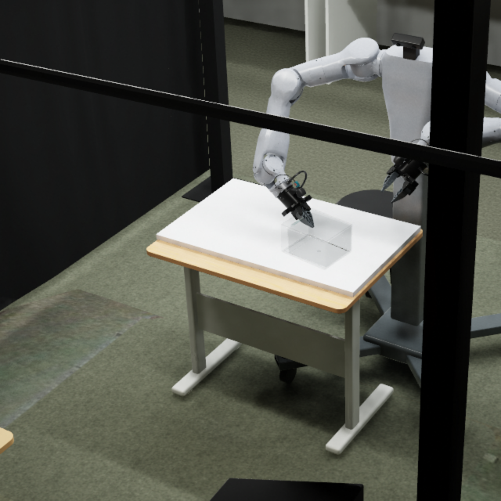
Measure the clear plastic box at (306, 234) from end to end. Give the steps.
True size ≈ 25.9 cm
Edge pixels: (281, 224), (350, 252)
Size in pixels = √((350 - 281)² + (252 - 224)²) = 74 px
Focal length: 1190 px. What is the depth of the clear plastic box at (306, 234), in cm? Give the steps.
Distance from the camera = focal length · true size / size in pixels = 1190 · 25.9 / 74 = 416.5 cm
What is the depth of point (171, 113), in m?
5.706
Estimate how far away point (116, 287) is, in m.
5.265
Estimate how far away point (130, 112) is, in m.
5.447
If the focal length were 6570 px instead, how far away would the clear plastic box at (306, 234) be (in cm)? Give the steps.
Distance from the camera = focal length · true size / size in pixels = 6570 · 25.9 / 74 = 2299.5 cm
